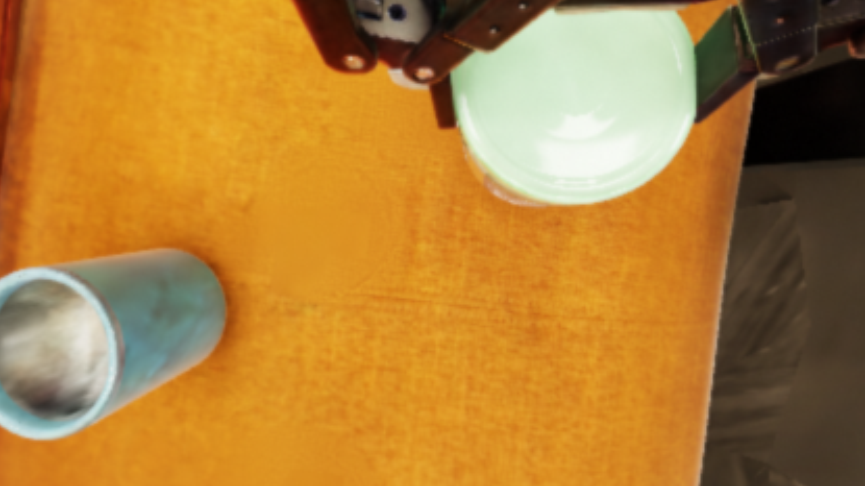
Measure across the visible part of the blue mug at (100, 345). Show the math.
Real size ≈ 7.7 cm
Edge pixels: (59, 263), (129, 403)
Apparent size = sqrt((129 - 59)^2 + (403 - 263)^2) = 157 px
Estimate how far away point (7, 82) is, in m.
0.298
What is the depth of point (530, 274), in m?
0.264
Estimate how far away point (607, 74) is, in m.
0.140
